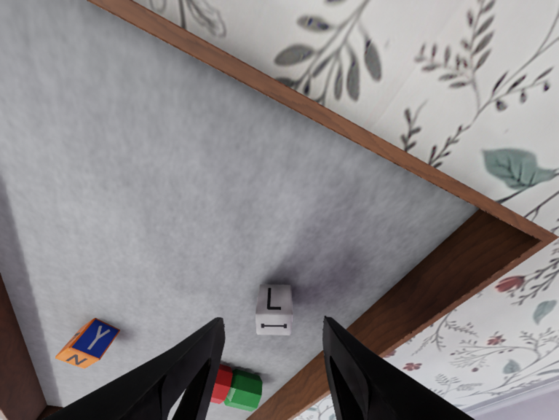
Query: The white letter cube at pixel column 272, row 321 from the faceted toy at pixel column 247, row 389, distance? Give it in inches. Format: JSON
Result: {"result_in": 4}
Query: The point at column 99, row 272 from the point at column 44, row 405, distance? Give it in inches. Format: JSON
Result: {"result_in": 10}
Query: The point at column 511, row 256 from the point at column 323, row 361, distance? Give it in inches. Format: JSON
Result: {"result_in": 5}
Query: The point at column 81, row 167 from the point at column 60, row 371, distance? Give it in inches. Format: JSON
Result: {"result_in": 9}
